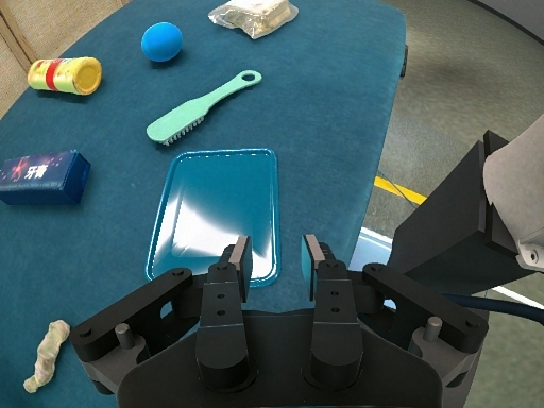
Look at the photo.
**Question:** Please identify which of the spot at pixel (326, 185) and the yellow bottle located at (49, 75) is nearest the camera. Use a full sentence.
**Answer:** Of the spot at pixel (326, 185) and the yellow bottle located at (49, 75), the one in front from the camera's view is the spot at pixel (326, 185).

**Question:** Looking at this photo, is the blue ball located at (164, 43) or the dark blue long box located at (33, 180) farther from where the picture was taken? Use a full sentence.
**Answer:** For the blue ball located at (164, 43) versus the dark blue long box located at (33, 180), the deeper object is the blue ball.

**Question:** Estimate how far from the lens the clear plastic food package located at (256, 12) is. I need it in cm. Use a full sentence.
**Answer:** The clear plastic food package located at (256, 12) has a depth from the camera of 35.7 cm.

**Question:** Tell me the distance between the camera and the mint green brush located at (177, 120). I need it in cm. Use a full sentence.
**Answer:** Measured from the camera, the mint green brush located at (177, 120) is 27.9 cm away.

**Question:** Need depth of the spot at pixel (23, 235) from the camera. I need it in cm. Use a full sentence.
**Answer:** The spot at pixel (23, 235) appears at a camera distance of 23.8 cm.

**Question:** Could you estimate how far the spot at pixel (69, 361) is from the camera (cm)? Use a full sentence.
**Answer:** From the look of it, the spot at pixel (69, 361) is 17.9 cm from the camera.

**Question:** How much distance separates the camera from the spot at pixel (369, 285) (cm)? Use a full sentence.
**Answer:** In camera coordinates, the spot at pixel (369, 285) has a depth of 10.2 cm.

